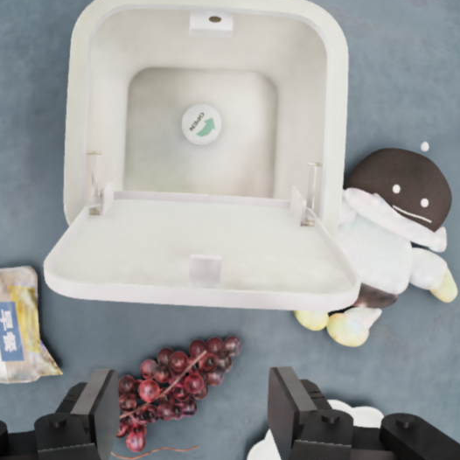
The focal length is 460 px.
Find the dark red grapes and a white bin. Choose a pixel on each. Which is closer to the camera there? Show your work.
Dark red grapes: at (203, 367), depth ≈ 39.4 cm
White bin: at (243, 207), depth ≈ 25.1 cm
Comparison: 25.1 < 39.4
Closer to the camera: white bin
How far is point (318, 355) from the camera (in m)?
0.411
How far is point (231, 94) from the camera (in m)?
0.363
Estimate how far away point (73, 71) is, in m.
0.210
